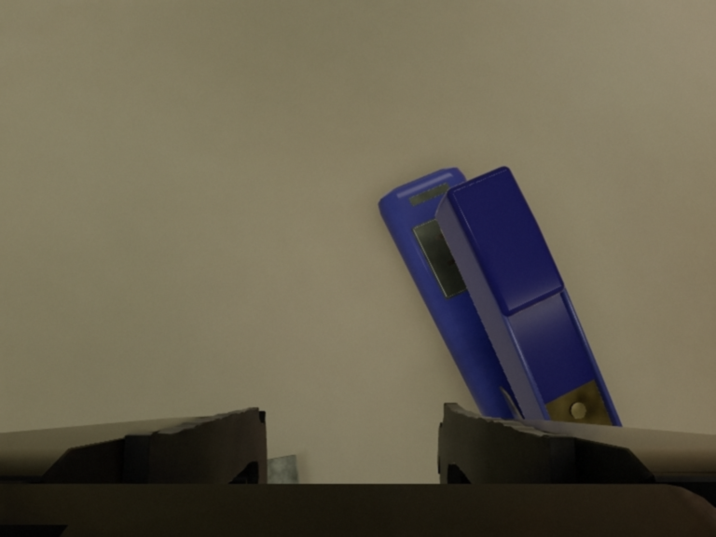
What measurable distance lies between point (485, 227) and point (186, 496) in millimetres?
145

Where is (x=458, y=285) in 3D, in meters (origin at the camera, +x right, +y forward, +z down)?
(0.035, 0.216, 0.006)

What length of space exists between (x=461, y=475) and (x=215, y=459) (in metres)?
0.05

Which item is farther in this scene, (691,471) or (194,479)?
(194,479)

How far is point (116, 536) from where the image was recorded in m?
0.04

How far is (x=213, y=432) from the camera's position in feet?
0.26

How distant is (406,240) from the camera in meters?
0.22

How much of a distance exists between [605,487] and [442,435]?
0.08 m

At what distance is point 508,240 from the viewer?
0.18 meters

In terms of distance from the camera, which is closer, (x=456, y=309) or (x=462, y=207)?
(x=462, y=207)

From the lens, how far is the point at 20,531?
0.04 meters

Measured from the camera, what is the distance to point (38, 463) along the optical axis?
0.156 ft

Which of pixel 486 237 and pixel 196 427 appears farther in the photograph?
pixel 486 237

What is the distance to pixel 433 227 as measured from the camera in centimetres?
21.9

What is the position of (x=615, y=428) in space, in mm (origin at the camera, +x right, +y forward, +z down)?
(30, 72, 19)

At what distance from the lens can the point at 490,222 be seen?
7.00 inches

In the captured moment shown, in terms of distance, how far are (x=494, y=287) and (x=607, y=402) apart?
0.05m

